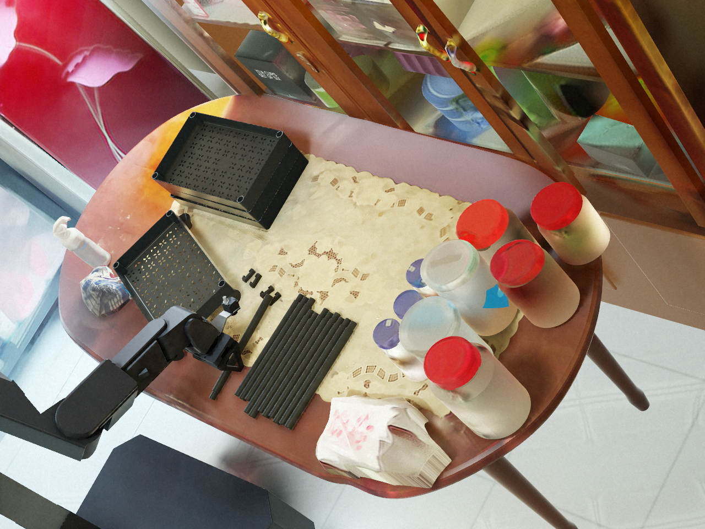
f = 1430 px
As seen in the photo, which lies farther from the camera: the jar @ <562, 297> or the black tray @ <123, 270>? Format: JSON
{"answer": "black tray"}
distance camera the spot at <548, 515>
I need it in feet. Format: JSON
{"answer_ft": 10.0}
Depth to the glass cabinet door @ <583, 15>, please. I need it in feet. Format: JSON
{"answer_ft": 7.2}
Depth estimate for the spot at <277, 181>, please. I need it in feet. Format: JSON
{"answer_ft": 10.2}
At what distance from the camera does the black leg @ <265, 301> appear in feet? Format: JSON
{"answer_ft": 9.8}
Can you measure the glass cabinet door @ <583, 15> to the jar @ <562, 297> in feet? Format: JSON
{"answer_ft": 1.8}
